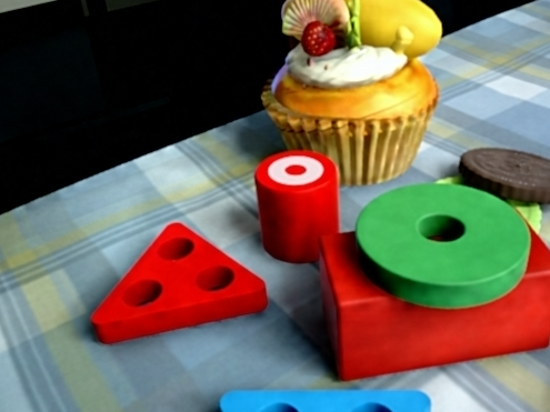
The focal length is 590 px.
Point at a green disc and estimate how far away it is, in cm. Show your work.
Pixel: (481, 229)
Endpoints: (355, 245), (530, 245)
Span in the image = 530 - 355 = 175 px
Physical span ≈ 4.2 cm
Depth = focal length · physical span / span in the image = 590 · 4.2 / 175 = 14.2 cm
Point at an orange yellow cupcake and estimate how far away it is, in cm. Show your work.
Pixel: (346, 36)
Endpoints: (284, 64), (437, 102)
Span in the image = √((437 - 284)² + (102 - 64)²) = 158 px
Physical span ≈ 6.1 cm
Depth = focal length · physical span / span in the image = 590 · 6.1 / 158 = 22.8 cm
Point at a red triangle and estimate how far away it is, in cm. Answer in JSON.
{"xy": [241, 294], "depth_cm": 17.5}
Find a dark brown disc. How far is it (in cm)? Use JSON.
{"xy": [516, 174], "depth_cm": 21.7}
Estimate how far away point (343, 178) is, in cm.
23.4
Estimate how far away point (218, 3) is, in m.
0.885
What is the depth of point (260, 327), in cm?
17.6
